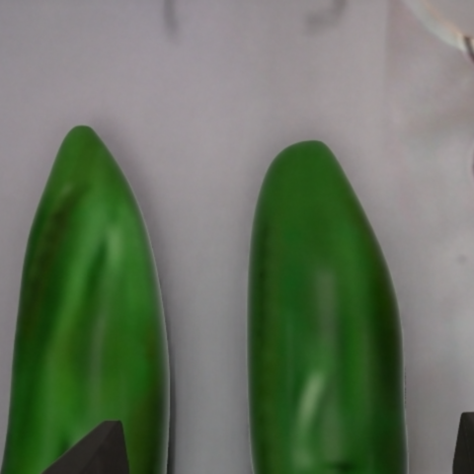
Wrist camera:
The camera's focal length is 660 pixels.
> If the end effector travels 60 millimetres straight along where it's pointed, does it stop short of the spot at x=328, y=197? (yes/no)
Yes.
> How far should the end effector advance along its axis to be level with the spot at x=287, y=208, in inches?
3.5 inches.
